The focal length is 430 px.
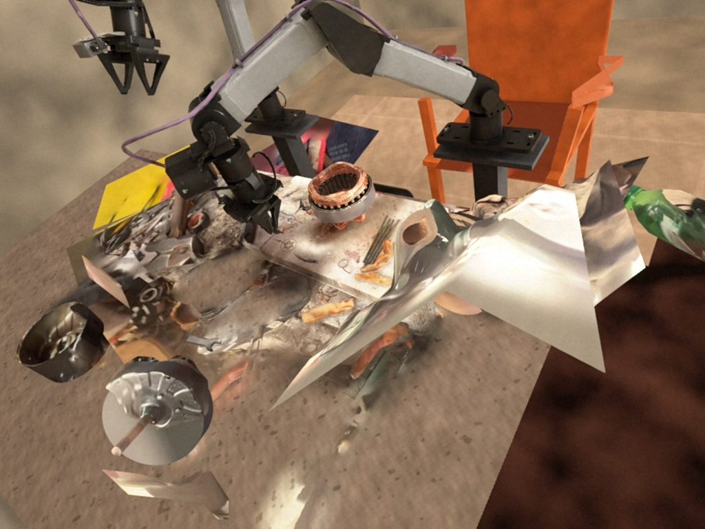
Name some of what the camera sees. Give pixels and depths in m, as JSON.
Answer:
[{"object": "green plastic bottle", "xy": [668, 218], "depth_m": 0.592}, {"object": "grey motor cover", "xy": [176, 411], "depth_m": 0.568}, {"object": "black motor housing cup", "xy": [44, 348], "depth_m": 0.833}, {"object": "curved orange strip", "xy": [325, 310], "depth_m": 0.736}]

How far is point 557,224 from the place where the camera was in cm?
40.6

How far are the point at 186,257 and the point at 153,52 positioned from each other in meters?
0.40

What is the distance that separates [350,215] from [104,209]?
614mm

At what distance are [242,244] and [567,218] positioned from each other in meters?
0.67

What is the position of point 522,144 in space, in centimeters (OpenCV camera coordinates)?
(32.6, -23.1, 82.2)

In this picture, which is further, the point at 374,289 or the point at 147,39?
the point at 147,39

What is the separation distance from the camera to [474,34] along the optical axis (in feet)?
5.37

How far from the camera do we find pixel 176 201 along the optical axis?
1.02 metres

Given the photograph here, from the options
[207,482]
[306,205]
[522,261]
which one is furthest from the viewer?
[306,205]

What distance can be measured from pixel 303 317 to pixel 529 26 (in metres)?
1.40

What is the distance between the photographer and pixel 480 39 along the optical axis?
5.375ft

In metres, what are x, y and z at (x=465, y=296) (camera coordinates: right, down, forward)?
(0.100, 0.028, 0.379)

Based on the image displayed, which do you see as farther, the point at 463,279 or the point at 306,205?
the point at 306,205

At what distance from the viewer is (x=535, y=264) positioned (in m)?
0.38

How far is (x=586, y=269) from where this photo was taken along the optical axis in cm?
36.4

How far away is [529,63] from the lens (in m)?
1.60

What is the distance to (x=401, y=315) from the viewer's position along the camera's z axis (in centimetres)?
42.2
